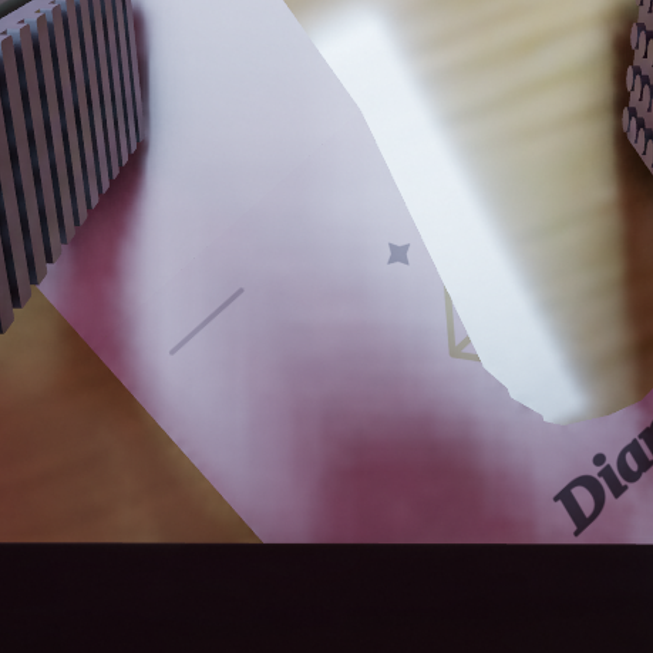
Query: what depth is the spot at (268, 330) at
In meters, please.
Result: Along the camera's viewing axis, the spot at (268, 330) is 0.125 m out.
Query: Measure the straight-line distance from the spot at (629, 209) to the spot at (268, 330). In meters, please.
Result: The distance from the spot at (629, 209) to the spot at (268, 330) is 0.049 m.
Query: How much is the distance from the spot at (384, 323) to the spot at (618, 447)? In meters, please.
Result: Measured in 3D, the distance from the spot at (384, 323) to the spot at (618, 447) is 0.033 m.
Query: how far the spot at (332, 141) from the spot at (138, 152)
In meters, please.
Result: Straight-line distance, the spot at (332, 141) to the spot at (138, 152): 0.025 m.
